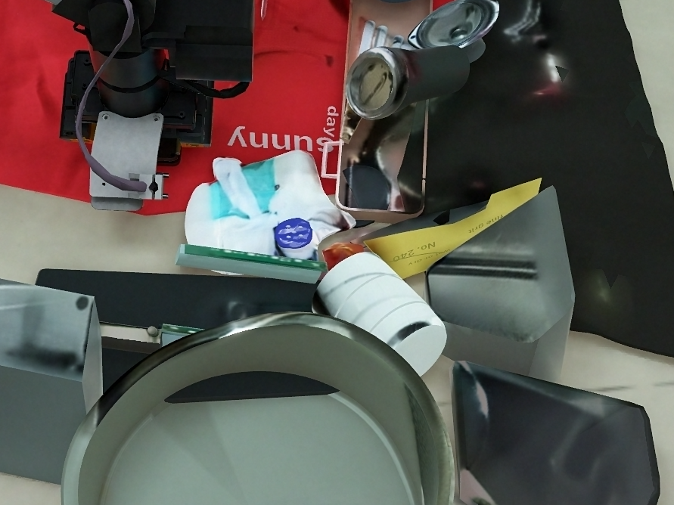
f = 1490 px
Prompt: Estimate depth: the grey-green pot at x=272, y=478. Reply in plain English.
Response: Estimated at 1.146 m.

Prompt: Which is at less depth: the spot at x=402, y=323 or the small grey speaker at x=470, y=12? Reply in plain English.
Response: Closer: the spot at x=402, y=323

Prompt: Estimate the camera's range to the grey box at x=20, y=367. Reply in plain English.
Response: Roughly 1.049 m from the viewpoint.

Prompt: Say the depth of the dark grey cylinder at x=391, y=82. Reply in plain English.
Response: Roughly 1.234 m from the viewpoint.

